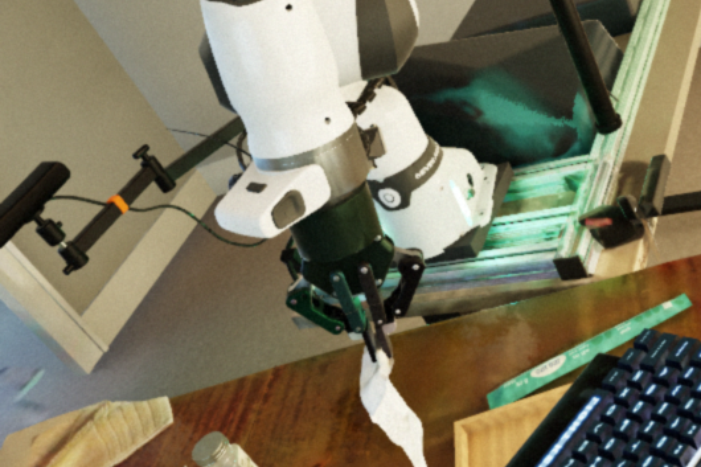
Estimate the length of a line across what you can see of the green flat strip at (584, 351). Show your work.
Physical span ≈ 25.9 cm
Opposite edges: (488, 403), (687, 296)
Apparent span = sqrt((687 - 488)^2 + (403 - 296)^2) = 226 px
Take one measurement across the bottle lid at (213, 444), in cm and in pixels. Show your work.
Physical span ≈ 4.3 cm
Opposite edges: (196, 462), (224, 435)
Apparent span = sqrt((224 - 196)^2 + (462 - 435)^2) = 39 px
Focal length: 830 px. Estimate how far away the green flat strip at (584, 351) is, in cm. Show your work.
Distance = focal length * physical span / apparent span = 830 * 25.9 / 226 = 95.1 cm
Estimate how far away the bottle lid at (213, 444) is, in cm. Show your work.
Distance = focal length * physical span / apparent span = 830 * 4.3 / 39 = 91.5 cm
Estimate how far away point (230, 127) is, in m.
1.32
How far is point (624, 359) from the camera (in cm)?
59.8
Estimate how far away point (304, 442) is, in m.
1.07
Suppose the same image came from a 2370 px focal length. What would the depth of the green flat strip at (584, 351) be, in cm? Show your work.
Distance = focal length * physical span / apparent span = 2370 * 25.9 / 226 = 271.6 cm
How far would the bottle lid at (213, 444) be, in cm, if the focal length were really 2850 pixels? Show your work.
Distance = focal length * physical span / apparent span = 2850 * 4.3 / 39 = 314.2 cm
